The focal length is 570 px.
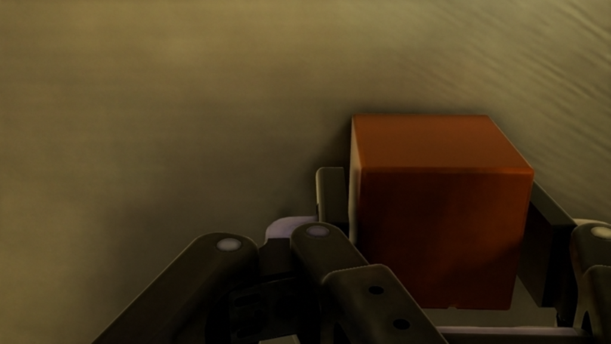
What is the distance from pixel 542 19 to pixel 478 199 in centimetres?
5.7

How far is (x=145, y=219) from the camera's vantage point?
18.1 cm

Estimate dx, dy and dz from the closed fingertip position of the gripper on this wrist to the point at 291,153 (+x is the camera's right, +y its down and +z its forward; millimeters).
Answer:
(-37, -13, 1)

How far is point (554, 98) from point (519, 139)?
15 millimetres

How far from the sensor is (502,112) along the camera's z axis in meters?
0.164

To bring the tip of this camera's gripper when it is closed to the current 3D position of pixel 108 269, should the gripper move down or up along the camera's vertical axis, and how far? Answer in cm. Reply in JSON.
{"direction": "down", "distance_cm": 2.4}

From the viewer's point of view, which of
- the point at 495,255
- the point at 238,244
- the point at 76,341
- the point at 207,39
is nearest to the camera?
the point at 238,244

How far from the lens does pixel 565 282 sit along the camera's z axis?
0.125 m

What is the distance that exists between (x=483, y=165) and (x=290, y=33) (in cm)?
6.3

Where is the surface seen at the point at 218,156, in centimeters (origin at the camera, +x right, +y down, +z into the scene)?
(-2.6, -0.5, 17.2)

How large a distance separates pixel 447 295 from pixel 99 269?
113mm

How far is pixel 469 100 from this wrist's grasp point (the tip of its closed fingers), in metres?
0.031

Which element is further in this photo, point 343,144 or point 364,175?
point 343,144

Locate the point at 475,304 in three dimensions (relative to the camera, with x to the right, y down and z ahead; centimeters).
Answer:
(4.2, 3.3, 14.2)

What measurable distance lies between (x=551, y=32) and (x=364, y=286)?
0.100m

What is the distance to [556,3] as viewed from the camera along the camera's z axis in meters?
0.151

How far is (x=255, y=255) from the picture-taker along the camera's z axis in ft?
0.375

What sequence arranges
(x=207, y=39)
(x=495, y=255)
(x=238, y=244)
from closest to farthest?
(x=238, y=244)
(x=495, y=255)
(x=207, y=39)

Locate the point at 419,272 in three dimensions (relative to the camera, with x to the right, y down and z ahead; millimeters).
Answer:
(28, 24, 139)

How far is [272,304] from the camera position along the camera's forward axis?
4.62 inches

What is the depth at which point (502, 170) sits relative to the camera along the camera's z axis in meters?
0.128

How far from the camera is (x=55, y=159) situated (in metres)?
0.173

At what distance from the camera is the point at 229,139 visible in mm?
169

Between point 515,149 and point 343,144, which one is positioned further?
point 343,144

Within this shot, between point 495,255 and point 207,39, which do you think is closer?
point 495,255

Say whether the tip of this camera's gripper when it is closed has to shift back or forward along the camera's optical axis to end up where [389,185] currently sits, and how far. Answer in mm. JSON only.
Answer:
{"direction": "back", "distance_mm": 39}

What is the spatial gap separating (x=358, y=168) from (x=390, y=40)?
0.041m
